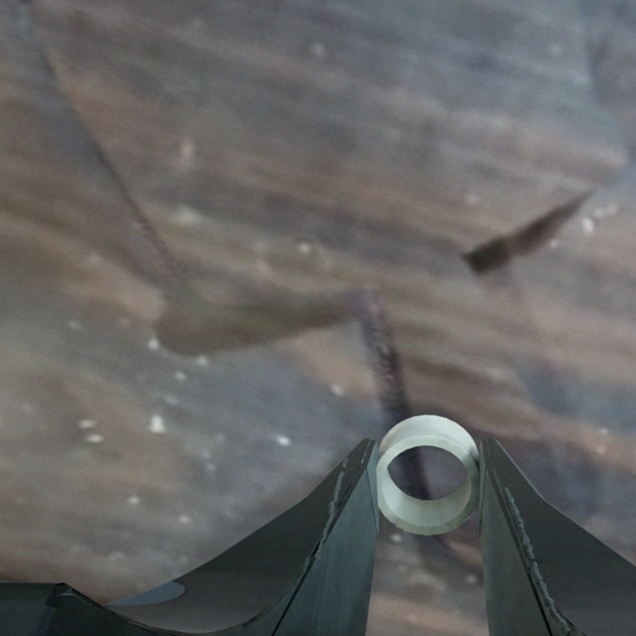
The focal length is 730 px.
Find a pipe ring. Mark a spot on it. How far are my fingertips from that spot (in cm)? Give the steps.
Where the fingertips would meet: at (426, 432), depth ≈ 14.0 cm
Pipe ring: at (436, 510), depth ≈ 14.9 cm
Forward = object depth - fingertip depth = 14.9 - 14.0 = 0.9 cm
Right of the fingertips ≈ 0.2 cm
Down from the fingertips ≈ 1.7 cm
Distance = √(forward² + right² + down²) = √(0.9² + 0.2² + 1.7²) = 1.9 cm
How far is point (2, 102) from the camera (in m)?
0.159
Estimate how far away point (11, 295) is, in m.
0.171
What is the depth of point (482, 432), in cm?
17.7
